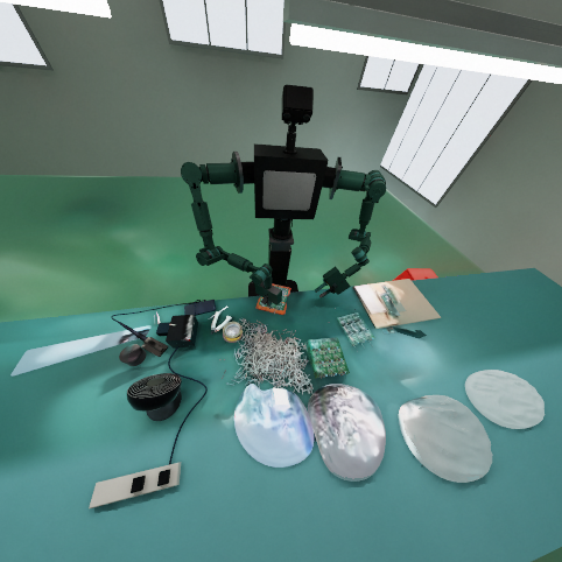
For this photo, is the flat pale strip at (41, 356) or the power strip at (141, 479) closer to the camera?
A) the flat pale strip
B) the power strip
B
For this photo, is the surface at (398, 398) or the surface at (109, 506) closer to the camera?
A) the surface at (398, 398)
B) the surface at (109, 506)
B
For this photo, is the plastic bag at (259, 421) or the surface at (491, 358) closer to the camera?
A) the surface at (491, 358)
B) the plastic bag at (259, 421)
B
For this photo, is the surface at (103, 472) or the surface at (468, 434) closer to the camera?
A) the surface at (103, 472)
B) the surface at (468, 434)
A
what is distance of the surface at (78, 464) to the camera
A) 65.3 centimetres
B) 45.8 centimetres
C) 32.1 centimetres
D) 22.5 centimetres
A
